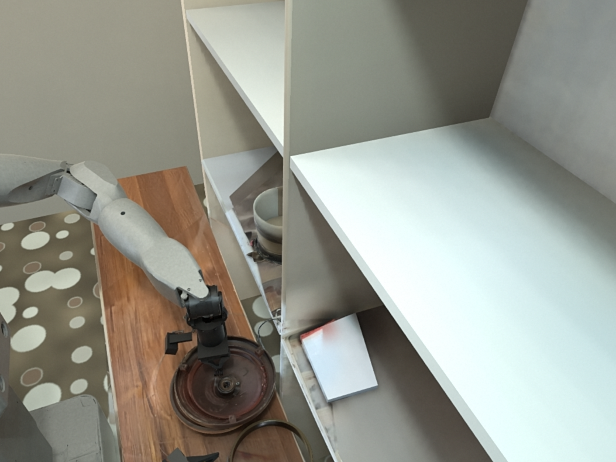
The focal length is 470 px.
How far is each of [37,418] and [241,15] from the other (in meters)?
1.243

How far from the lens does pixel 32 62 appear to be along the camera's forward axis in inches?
74.76

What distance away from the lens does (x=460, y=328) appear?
0.483 m

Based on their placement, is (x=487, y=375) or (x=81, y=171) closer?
(x=487, y=375)

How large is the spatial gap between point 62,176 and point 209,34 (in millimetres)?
466

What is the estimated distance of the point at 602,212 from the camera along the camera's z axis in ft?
2.088

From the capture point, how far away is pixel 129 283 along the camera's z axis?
139.4 centimetres

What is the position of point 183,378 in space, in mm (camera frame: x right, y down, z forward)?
(-292, 345, 1104)

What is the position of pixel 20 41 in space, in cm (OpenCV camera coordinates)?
(-114.1, -75.1, 183.5)

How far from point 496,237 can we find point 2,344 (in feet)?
2.828

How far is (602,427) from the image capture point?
0.412 m

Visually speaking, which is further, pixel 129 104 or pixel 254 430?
pixel 129 104

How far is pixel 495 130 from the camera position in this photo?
78.9 centimetres

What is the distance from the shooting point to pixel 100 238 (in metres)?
1.529

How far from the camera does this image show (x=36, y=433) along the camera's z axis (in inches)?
43.80

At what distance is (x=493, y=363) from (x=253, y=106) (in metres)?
0.577

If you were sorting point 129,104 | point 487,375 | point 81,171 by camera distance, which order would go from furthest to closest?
point 129,104
point 81,171
point 487,375
